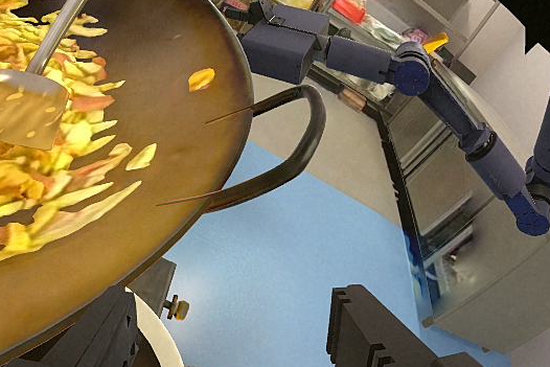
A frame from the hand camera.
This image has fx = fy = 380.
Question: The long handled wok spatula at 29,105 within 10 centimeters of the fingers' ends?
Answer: No.

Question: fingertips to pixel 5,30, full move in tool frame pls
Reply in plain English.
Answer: In gripper coordinates, the offset from the fingertips to pixel 5,30 is 25.7 centimeters left, 16.4 centimeters up and 30.0 centimeters forward.

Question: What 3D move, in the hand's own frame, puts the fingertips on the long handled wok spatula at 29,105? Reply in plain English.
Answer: The fingertips will meet the long handled wok spatula at 29,105 after a gripper-frame move of 16.5 centimeters left, 6.7 centimeters up and 20.9 centimeters forward.

